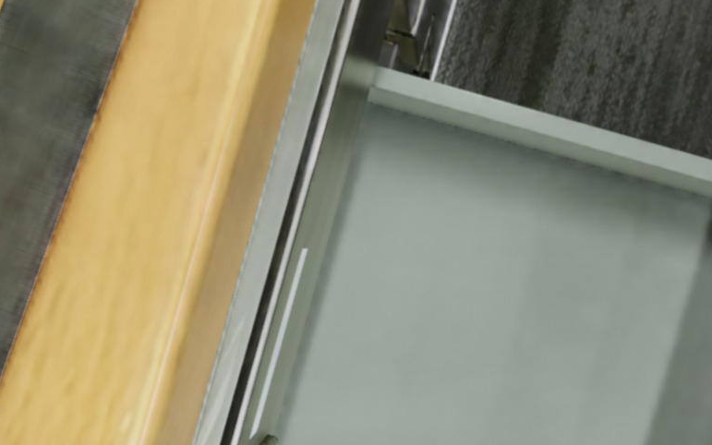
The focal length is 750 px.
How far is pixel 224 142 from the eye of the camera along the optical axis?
159mm

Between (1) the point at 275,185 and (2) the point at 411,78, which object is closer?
(1) the point at 275,185

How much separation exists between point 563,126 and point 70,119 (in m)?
0.229

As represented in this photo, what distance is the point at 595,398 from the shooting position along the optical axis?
390mm

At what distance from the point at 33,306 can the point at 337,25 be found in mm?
120

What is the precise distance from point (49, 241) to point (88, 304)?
0.015 m

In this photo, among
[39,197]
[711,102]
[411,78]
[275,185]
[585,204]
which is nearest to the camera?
[39,197]

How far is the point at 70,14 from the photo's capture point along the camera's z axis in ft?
0.523

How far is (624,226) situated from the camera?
38.7 cm

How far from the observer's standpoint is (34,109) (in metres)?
0.160

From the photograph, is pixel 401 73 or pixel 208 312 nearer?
pixel 208 312

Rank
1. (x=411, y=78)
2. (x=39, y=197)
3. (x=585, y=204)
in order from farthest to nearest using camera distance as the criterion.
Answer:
(x=585, y=204) → (x=411, y=78) → (x=39, y=197)

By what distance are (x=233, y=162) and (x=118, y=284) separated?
0.035 m

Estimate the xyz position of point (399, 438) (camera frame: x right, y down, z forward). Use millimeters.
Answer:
(24, 115, 401)

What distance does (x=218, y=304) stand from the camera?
0.602ft

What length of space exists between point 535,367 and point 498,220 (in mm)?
81

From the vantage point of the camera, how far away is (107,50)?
0.521 ft

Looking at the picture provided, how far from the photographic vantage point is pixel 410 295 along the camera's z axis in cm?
40.0

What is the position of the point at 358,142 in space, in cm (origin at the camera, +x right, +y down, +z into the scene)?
(0.2, -4.2, 40.1)

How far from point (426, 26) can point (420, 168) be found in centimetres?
11.4

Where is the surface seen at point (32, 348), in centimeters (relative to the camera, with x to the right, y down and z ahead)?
(-6.7, 2.6, 16.4)

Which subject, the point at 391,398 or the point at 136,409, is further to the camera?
the point at 391,398

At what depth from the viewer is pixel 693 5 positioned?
106.5 cm
